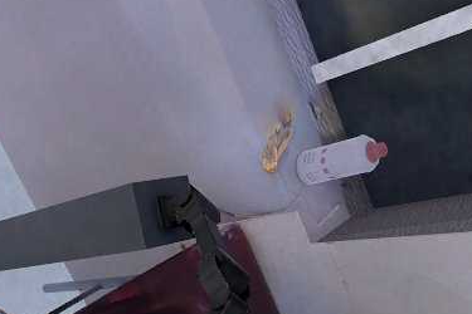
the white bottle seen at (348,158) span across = 8 cm
